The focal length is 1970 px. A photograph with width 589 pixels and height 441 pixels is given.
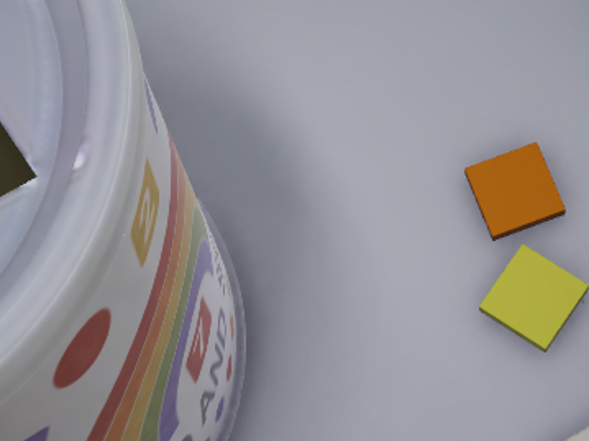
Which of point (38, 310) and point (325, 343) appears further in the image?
point (325, 343)

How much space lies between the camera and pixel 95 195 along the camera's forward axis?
0.438 meters

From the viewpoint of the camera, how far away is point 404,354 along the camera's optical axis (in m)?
0.641

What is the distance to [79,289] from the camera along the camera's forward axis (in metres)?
0.445

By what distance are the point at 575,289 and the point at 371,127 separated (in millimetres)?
90

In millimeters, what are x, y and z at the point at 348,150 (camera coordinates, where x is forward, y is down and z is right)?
(666, -24, 18)

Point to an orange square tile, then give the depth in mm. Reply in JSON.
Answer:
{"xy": [509, 186], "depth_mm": 649}

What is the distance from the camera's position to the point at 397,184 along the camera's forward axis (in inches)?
25.97

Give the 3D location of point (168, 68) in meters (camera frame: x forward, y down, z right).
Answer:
(0.682, -0.053, -0.044)

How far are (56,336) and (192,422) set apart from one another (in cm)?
15.2

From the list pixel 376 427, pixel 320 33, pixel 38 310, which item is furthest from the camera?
pixel 320 33

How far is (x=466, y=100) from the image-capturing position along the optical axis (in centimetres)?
66.7

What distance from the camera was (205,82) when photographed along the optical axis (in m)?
0.679

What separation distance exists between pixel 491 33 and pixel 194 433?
177 mm

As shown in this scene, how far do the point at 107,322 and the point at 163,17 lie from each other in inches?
9.03

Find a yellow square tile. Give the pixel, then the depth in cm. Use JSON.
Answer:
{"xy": [543, 287], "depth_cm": 63.7}

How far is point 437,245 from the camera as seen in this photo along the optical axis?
65.1 centimetres

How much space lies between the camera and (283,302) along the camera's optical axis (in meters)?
0.651

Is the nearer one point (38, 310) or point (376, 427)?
point (38, 310)
